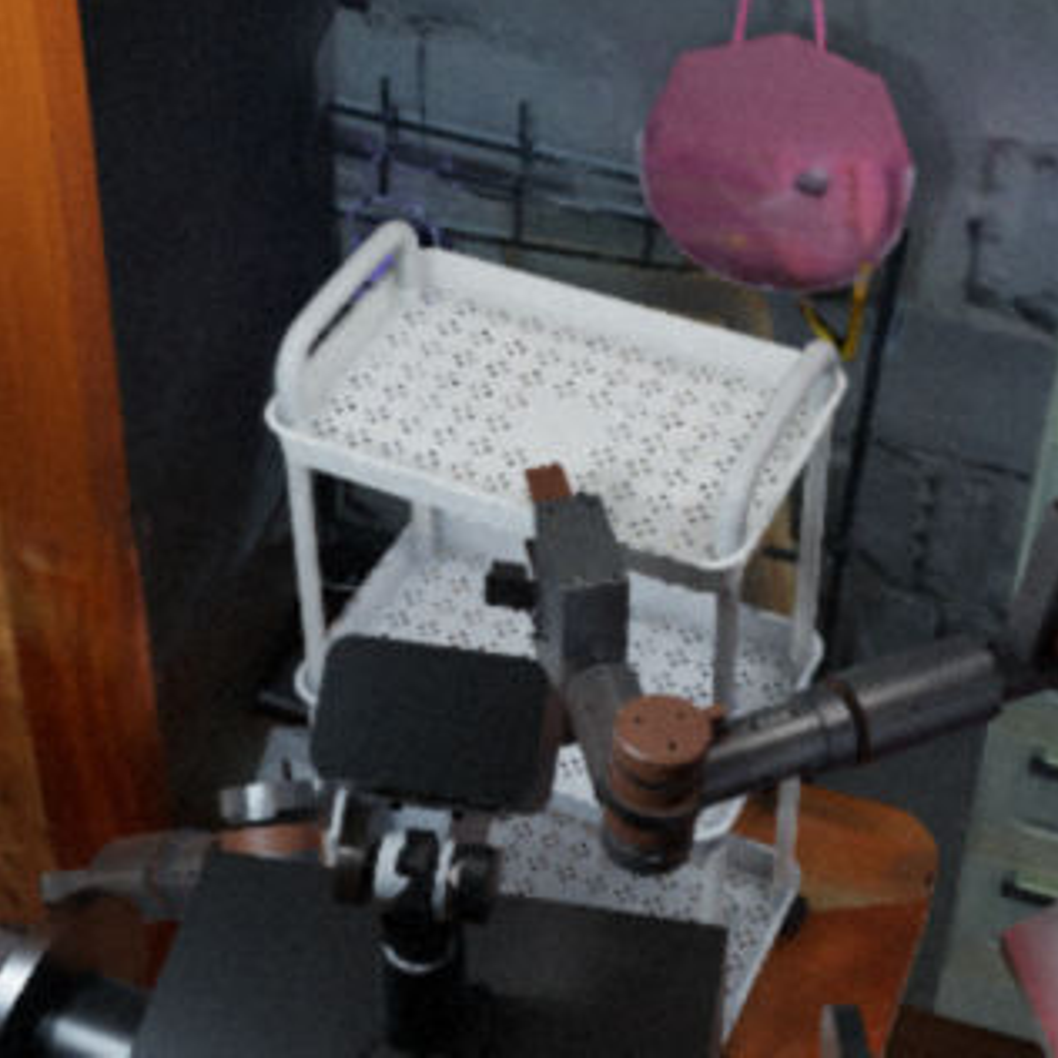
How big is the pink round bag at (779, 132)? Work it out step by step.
Real size ~ 22.7 cm
Endpoints: (676, 65), (903, 213)
Apparent size = sqrt((903 - 676)**2 + (213 - 65)**2) = 271 px
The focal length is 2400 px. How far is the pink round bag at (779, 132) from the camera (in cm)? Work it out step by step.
Depth = focal length * real size / apparent size = 2400 * 22.7 / 271 = 201.0 cm
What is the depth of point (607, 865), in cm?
211.4
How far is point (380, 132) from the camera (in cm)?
224.7
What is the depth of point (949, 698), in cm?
145.2
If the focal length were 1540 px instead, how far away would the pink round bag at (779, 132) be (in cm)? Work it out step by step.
Depth = focal length * real size / apparent size = 1540 * 22.7 / 271 = 129.0 cm
